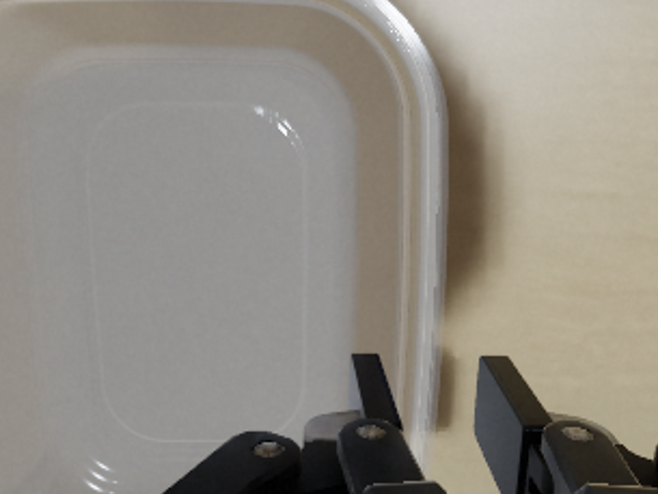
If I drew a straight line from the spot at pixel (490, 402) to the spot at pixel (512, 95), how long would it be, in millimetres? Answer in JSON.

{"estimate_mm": 125}

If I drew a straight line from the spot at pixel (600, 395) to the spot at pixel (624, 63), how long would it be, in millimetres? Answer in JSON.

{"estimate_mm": 124}

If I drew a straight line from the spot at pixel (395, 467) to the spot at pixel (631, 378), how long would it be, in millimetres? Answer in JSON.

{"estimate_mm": 191}

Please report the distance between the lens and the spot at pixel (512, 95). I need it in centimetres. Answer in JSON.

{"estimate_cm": 24.4}

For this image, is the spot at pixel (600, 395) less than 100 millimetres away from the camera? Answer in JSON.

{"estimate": false}

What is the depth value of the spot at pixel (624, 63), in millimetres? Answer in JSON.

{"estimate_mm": 242}

